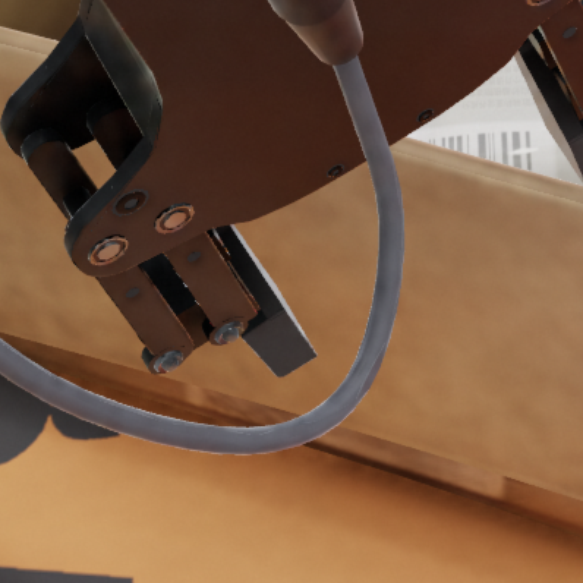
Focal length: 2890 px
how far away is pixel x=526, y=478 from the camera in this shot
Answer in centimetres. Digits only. 54.4
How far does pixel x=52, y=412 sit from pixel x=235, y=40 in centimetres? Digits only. 24.0
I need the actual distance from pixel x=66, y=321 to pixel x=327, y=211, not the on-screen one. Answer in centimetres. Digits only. 7.5
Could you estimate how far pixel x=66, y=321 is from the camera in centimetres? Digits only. 57.6
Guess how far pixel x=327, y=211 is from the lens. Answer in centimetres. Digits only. 52.6
